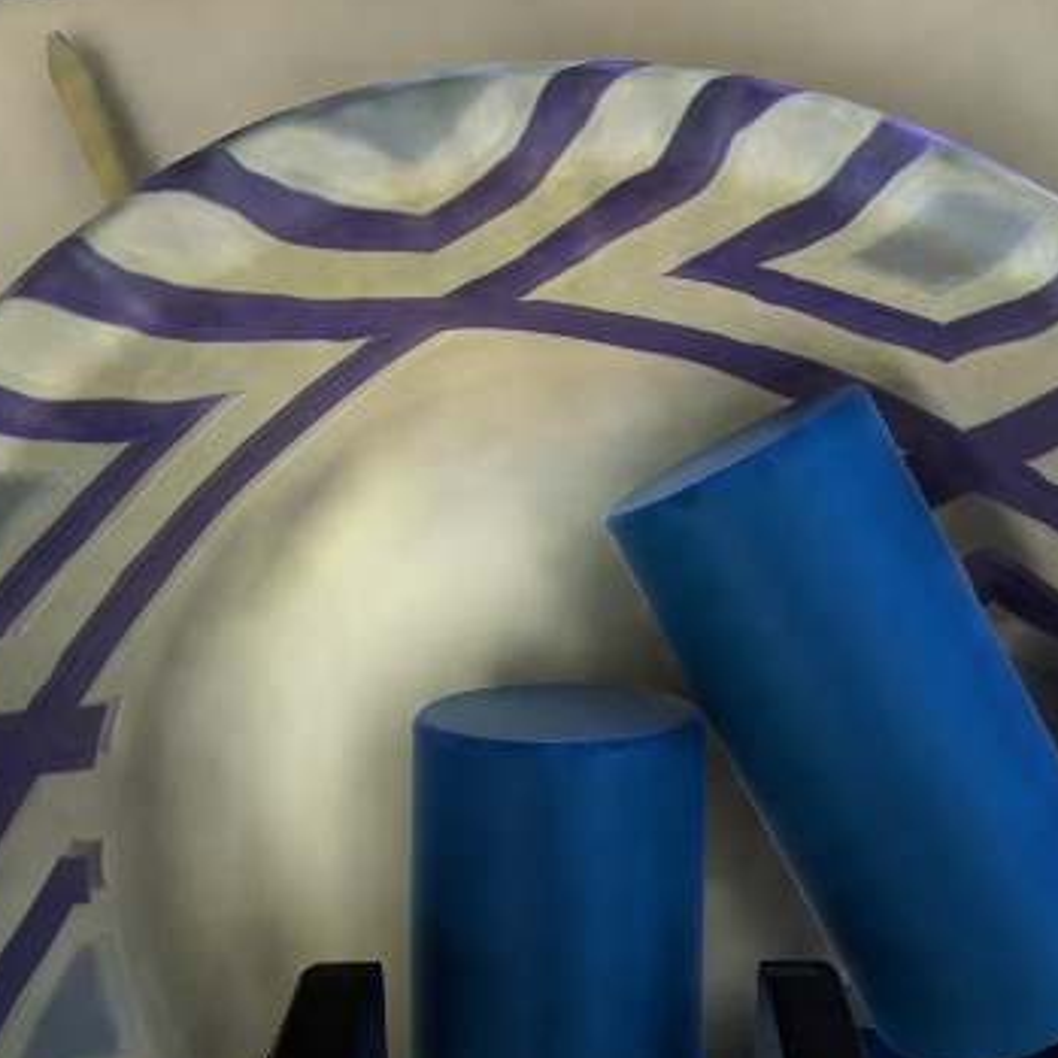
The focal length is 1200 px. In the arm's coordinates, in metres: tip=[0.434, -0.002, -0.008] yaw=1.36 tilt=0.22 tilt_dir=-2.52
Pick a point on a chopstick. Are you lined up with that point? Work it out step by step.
Chopstick: pixel (92, 134)
Spot straight below the gripper: (611, 908)
Offset right in the picture: about -0.067 m
Offset up in the picture: about 0.089 m
Picture right, in the arm's axes = (cos(yaw), sin(yaw)) = (cos(1.36), sin(1.36)) = (0.209, 0.978)
Picture up, in the arm's axes = (-sin(yaw), cos(yaw)) = (-0.978, 0.209)
Move = offset right * picture right + offset up * picture up = -0.067 * (0.209, 0.978) + 0.089 * (-0.978, 0.209) = (-0.101, -0.047) m
New position = tip + move = (0.434, -0.002) + (-0.101, -0.047) = (0.333, -0.049) m
Distance to move = sqrt((-0.101)^2 + (-0.047)^2) = 0.111 m
Lined up (within 0.02 m)? 0.111 >= 0.02, so no
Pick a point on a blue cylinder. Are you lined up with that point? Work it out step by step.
Blue cylinder: pixel (850, 571)
Spot straight below the gripper: (611, 908)
Offset right in the picture: about 0.025 m
Offset up in the picture: about 0.042 m
Picture right, in the arm's axes = (cos(yaw), sin(yaw)) = (cos(1.36), sin(1.36)) = (0.209, 0.978)
Picture up, in the arm's axes = (-sin(yaw), cos(yaw)) = (-0.978, 0.209)
Move = offset right * picture right + offset up * picture up = 0.025 * (0.209, 0.978) + 0.042 * (-0.978, 0.209) = (-0.036, 0.033) m
New position = tip + move = (0.434, -0.002) + (-0.036, 0.033) = (0.398, 0.031) m
Distance to move = sqrt((-0.036)^2 + 0.033^2) = 0.049 m
Lined up (within 0.02 m)? 0.049 >= 0.02, so no
